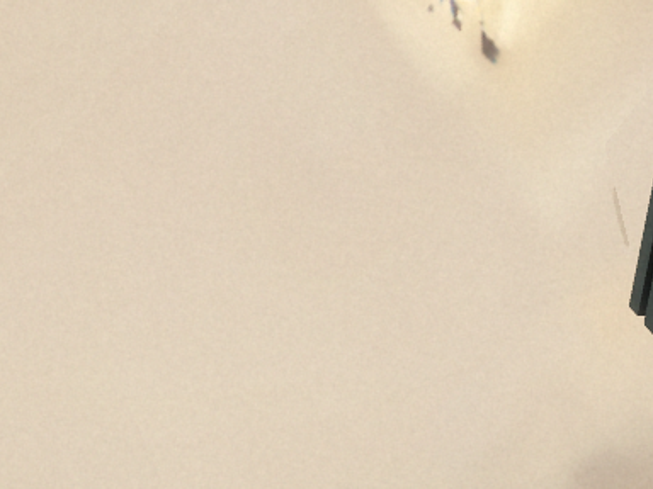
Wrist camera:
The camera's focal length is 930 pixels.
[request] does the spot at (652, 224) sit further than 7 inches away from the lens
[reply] No.
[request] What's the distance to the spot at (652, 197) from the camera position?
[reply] 4 inches.
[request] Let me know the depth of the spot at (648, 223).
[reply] 4 inches.
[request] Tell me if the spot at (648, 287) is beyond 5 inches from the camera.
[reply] No.
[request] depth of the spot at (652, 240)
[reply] 4 inches.
